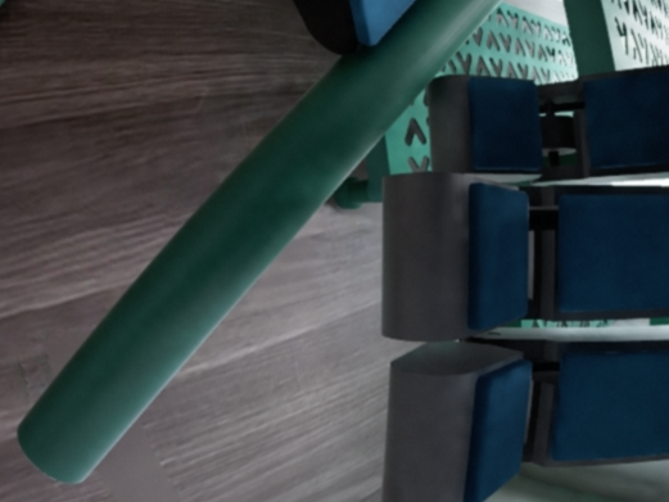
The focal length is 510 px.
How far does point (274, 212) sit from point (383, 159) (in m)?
0.297

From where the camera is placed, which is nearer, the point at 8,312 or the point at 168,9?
the point at 8,312

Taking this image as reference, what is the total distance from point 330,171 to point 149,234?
258mm

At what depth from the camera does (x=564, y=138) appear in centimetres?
12.1

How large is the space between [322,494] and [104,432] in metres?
0.388

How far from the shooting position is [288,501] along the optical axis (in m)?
0.411

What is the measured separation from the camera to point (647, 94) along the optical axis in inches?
3.93

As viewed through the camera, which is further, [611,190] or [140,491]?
[140,491]

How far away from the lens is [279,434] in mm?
404

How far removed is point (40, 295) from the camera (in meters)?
0.282

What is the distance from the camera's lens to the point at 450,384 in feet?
0.229

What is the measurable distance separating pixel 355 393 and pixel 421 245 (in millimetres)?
411

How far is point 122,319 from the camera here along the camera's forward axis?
9.9 centimetres

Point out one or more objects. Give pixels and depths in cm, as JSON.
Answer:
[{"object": "green tube", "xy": [292, 155], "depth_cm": 10.2}]

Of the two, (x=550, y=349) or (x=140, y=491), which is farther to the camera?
(x=140, y=491)

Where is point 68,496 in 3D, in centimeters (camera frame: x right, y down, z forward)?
(-18.1, 17.3, 28.9)

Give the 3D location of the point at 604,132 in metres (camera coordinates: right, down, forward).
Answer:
(0.065, -0.028, 0.108)

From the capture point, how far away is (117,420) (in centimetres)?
10.0
